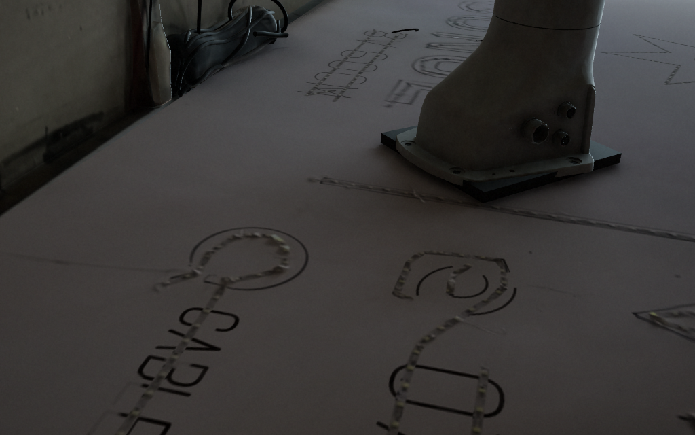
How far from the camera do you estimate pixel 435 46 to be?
1.187 metres

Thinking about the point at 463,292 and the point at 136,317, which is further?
the point at 463,292

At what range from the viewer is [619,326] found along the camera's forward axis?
0.510 m

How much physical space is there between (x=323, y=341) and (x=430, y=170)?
28.5 centimetres

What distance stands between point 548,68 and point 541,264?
0.735 ft

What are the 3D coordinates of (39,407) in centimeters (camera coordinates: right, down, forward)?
(-18.3, 11.3, 41.6)

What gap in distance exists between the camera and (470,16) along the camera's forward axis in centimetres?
140.3

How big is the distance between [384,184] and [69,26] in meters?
0.376

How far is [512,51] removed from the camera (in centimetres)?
70.7

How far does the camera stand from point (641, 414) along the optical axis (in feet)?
1.415

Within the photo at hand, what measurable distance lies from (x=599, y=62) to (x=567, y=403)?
0.841 metres

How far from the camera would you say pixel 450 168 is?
2.318 ft

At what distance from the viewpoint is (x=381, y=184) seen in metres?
0.704

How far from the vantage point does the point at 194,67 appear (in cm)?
94.3

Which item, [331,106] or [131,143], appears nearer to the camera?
[131,143]

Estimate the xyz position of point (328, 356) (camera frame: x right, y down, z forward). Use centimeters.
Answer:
(-1.2, 9.3, 46.7)

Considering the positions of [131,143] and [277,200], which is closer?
[277,200]
